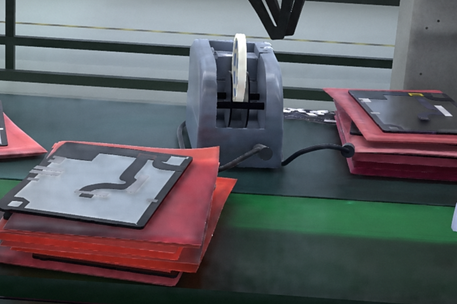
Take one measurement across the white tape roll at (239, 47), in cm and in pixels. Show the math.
Real size ≈ 8.7 cm
Edges: (239, 33), (239, 101)
Size in the image = 101 - 33 = 68 px
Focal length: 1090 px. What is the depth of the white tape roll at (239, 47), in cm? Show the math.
Distance = focal length · real size / size in the image = 1090 · 8.7 / 68 = 139.5 cm
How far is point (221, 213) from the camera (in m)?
1.280
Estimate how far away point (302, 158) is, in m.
1.495
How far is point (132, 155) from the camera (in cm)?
123.4
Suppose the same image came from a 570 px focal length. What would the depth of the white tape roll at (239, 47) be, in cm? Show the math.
Distance = focal length · real size / size in the image = 570 · 8.7 / 68 = 72.9 cm
